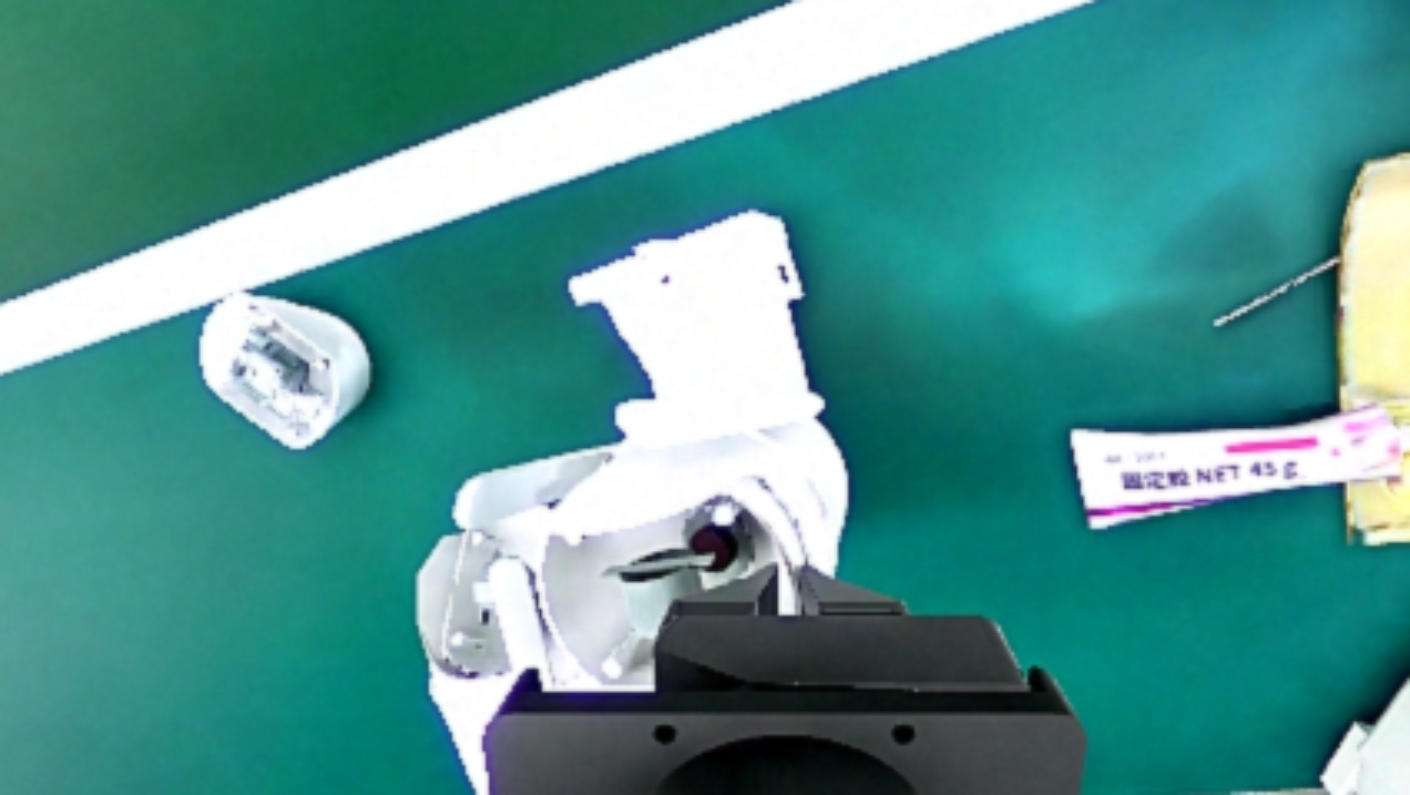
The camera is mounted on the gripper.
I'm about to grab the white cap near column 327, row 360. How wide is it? Roughly 9.0 cm.
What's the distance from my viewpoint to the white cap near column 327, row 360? Roughly 36.2 cm.
